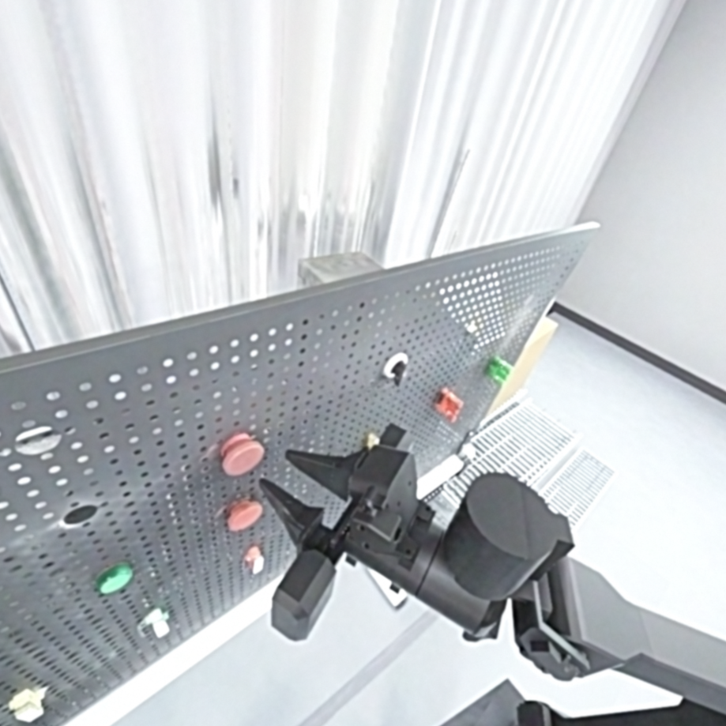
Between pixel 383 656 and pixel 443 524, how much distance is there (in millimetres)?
581

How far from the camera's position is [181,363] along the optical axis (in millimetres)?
271

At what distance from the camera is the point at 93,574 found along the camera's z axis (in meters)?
0.358

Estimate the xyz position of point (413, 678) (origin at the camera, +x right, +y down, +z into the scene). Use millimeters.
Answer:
(172, 1058, 1315)

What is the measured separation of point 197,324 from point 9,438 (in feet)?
0.403

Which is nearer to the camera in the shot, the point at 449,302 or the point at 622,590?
the point at 449,302

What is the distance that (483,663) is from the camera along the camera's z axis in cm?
138.0

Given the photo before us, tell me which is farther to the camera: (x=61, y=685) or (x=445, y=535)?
(x=61, y=685)

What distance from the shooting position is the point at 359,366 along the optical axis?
43.3 centimetres

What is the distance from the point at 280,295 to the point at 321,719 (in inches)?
57.27

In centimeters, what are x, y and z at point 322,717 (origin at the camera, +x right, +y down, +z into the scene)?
(-12.2, 108.8, 120.5)

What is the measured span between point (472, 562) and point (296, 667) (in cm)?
139.7

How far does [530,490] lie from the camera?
10.06 inches

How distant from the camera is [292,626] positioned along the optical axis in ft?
0.853

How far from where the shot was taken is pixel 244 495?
1.454ft

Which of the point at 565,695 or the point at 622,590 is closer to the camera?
the point at 565,695

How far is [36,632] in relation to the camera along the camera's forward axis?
0.359 metres
